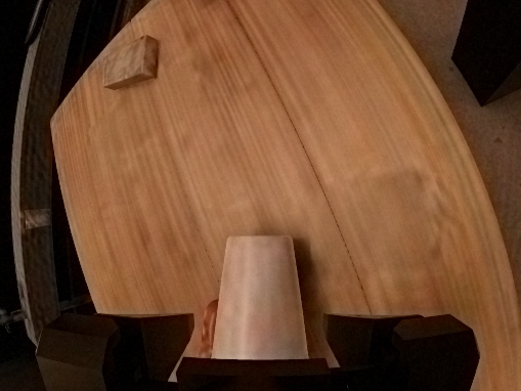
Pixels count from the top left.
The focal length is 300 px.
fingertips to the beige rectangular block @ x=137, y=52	6.7 in to the left / 11.1 in up / 7.1 in forward
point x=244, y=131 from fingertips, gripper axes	0.7 in to the left / 5.9 in up / 5.4 in forward
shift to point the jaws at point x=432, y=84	6.2 in to the right / 7.4 in up
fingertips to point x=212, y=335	5.8 in
